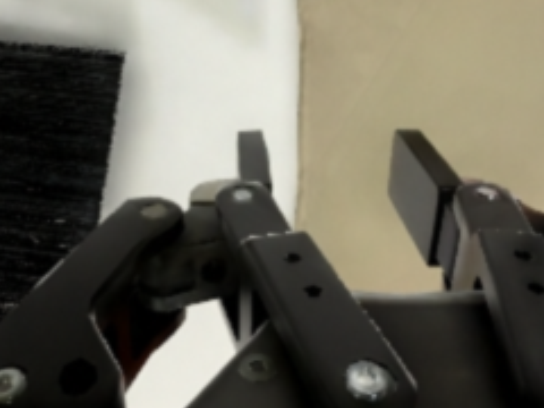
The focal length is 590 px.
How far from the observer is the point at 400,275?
26.8 centimetres

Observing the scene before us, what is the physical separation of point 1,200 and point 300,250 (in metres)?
0.161

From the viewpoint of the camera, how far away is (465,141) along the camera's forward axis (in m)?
0.241

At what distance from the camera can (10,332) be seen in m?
0.088

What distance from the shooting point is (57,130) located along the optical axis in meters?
0.210

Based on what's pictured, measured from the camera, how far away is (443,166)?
0.491 ft

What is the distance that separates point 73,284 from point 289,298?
3.6 cm

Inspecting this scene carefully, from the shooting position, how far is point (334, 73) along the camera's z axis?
0.729 ft

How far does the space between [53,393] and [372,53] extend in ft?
0.574

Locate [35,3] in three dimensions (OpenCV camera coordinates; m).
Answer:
(-0.087, -0.073, 0.202)

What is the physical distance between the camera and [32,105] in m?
0.205

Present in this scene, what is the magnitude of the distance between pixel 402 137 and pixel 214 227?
0.217 ft

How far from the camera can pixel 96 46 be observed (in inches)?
8.34

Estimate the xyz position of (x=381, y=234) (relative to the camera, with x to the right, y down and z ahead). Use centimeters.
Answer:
(4.5, 1.2, 25.8)

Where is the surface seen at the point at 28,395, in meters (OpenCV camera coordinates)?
(-0.031, 0.024, 0.078)

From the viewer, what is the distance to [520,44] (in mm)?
223
